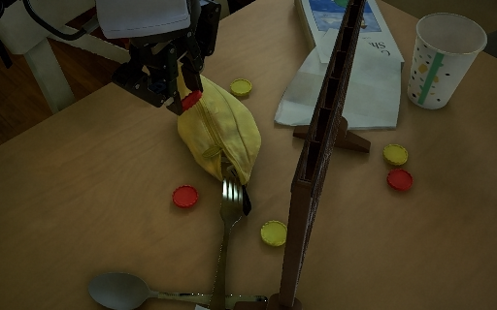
- Compared to 10cm, is the white cup wider? (Y/N)
- N.
- Let's figure out how wide the yellow disc near (390,151) is. A rough figure will do.
- Around 3cm.
- How far is the brown game rack near (316,139) located from the spoon near (121,292)? A rough figure will do.
- Around 28cm.
- Depth to the yellow disc near (390,151), please. A rough figure will do.
- Around 66cm.
- What's the distance from my viewpoint to the spoon near (121,292)? A rough figure will do.
- Around 53cm.
- From end to end, how long is the white cup? A rough figure will do.
- Around 13cm.
